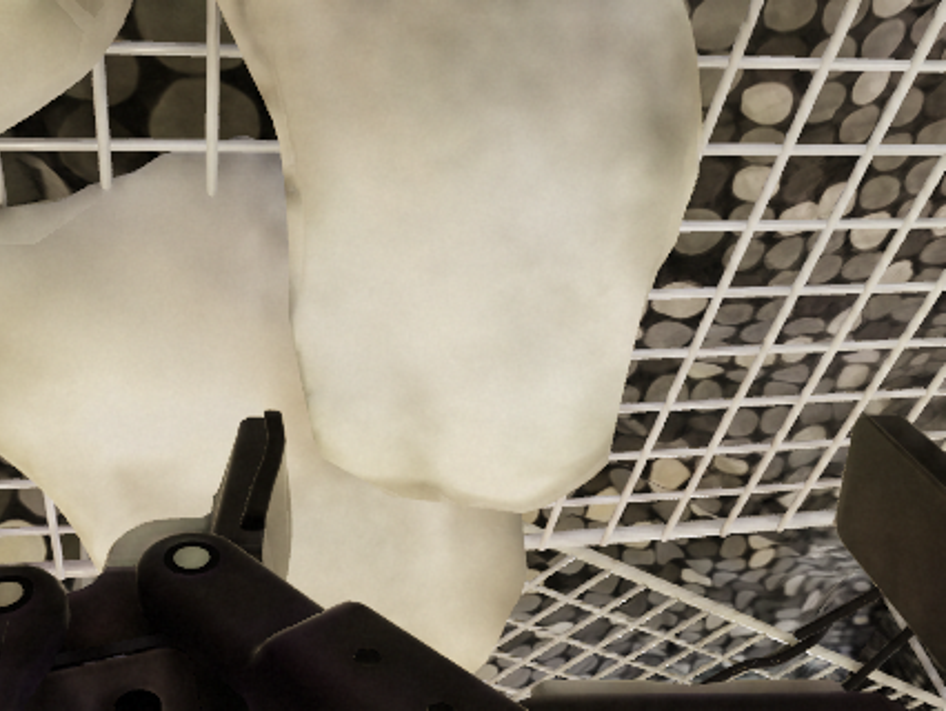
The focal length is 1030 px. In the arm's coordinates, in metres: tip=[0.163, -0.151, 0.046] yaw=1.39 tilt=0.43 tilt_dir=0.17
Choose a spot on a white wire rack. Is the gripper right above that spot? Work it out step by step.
White wire rack: at (685, 596)
Spot straight below the gripper: (486, 266)
Gap right in the image ≈ 0.161 m
Gap up in the image ≈ -0.324 m
Image right, in the arm's axes = (cos(yaw), sin(yaw)) = (cos(1.39), sin(1.39)) = (0.180, 0.984)
Image up, in the arm's axes = (-sin(yaw), cos(yaw)) = (-0.984, 0.180)
Move = gap right · image right + gap up · image up = 0.161 · (0.180, 0.984) + (-0.324) · (-0.984, 0.180) = (0.348, 0.100) m
Target = tip + move = (0.163, -0.151) + (0.348, 0.100) = (0.511, -0.051) m
Distance to move = √(0.348² + 0.100²) = 0.362 m
Lined up (within 0.02 m)? 0.362 ≥ 0.02, so no
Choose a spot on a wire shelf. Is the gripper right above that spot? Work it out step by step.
Wire shelf: at (640, 456)
Spot straight below the gripper: (486, 266)
Gap right in the image ≈ 0.095 m
Gap up in the image ≈ -0.168 m
Image right, in the arm's axes = (cos(yaw), sin(yaw)) = (cos(1.39), sin(1.39)) = (0.180, 0.984)
Image up, in the arm's axes = (-sin(yaw), cos(yaw)) = (-0.984, 0.180)
Move = gap right · image right + gap up · image up = 0.095 · (0.180, 0.984) + (-0.168) · (-0.984, 0.180) = (0.182, 0.063) m
Target = tip + move = (0.163, -0.151) + (0.182, 0.063) = (0.345, -0.088) m
Distance to move = √(0.182² + 0.063²) = 0.193 m
Lined up (within 0.02 m)? 0.193 ≥ 0.02, so no
